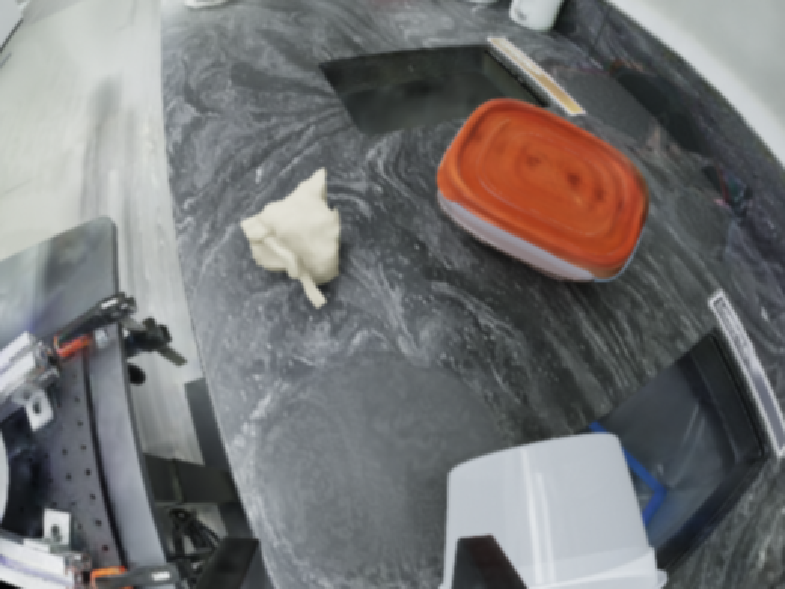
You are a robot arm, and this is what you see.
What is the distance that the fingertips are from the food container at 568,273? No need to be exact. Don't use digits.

nine inches

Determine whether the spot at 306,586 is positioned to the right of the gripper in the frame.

no

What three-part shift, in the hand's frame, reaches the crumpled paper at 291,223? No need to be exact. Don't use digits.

two inches left / four inches up / seven inches forward

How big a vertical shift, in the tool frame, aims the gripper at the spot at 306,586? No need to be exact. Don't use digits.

four inches down

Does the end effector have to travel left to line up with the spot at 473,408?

no

